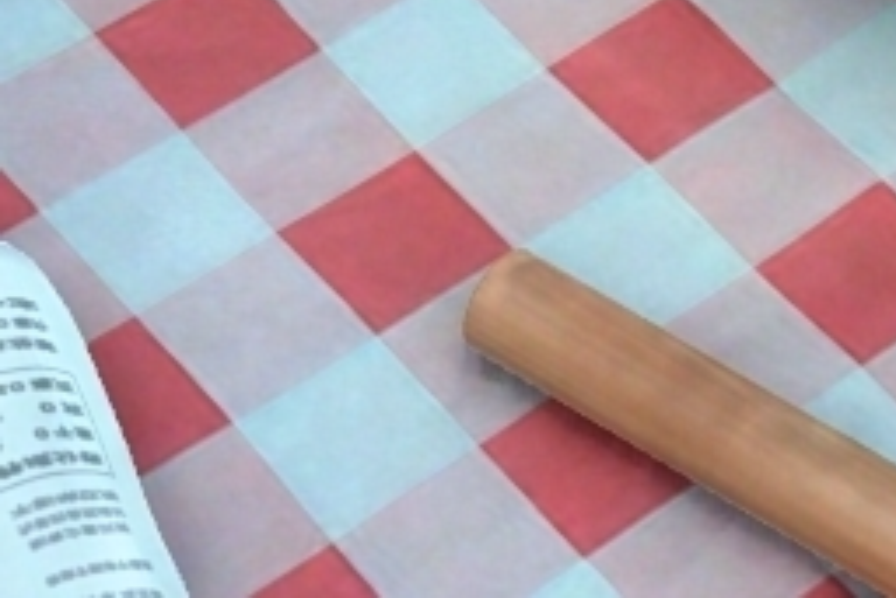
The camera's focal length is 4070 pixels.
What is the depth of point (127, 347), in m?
0.943
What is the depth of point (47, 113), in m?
0.991
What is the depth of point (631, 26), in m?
1.012
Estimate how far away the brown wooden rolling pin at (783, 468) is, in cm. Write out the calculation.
True size ~ 2.6 cm
Edge pixels: (755, 517), (813, 416)
Apparent size = sqrt((813 - 755)**2 + (517 - 416)**2) = 116 px
Distance = focal length * true size / apparent size = 4070 * 2.6 / 116 = 91.2 cm
